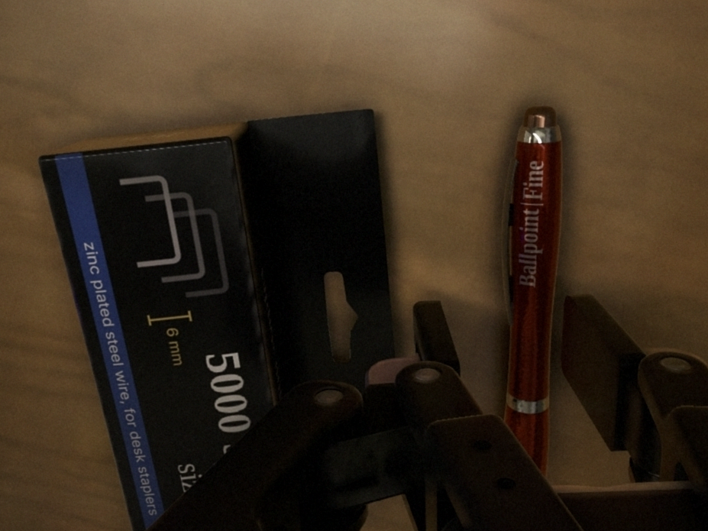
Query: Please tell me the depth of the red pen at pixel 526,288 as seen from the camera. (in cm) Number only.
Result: 17
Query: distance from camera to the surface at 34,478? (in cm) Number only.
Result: 19
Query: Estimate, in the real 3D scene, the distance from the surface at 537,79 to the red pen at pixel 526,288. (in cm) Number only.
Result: 5
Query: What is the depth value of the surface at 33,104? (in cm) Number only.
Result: 16
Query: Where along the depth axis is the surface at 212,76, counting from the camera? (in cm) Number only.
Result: 16
